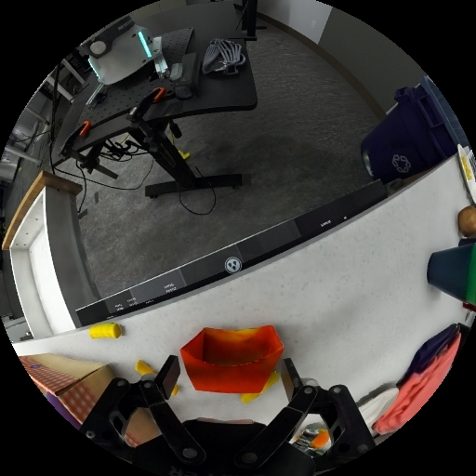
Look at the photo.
Your fingertips get to the surface at (392,343) if you move the hand 22.1 centimeters right, 3.8 centimeters down and 0.9 centimeters forward.
From the lens, the surface at (232,411) is about 13.4 centimeters away.
Distance from the claw tips to the surface at (404,257) is estimated at 22.7 centimeters.
For the jaws to point directly at the surface at (232,411), the camera frame direction is down.
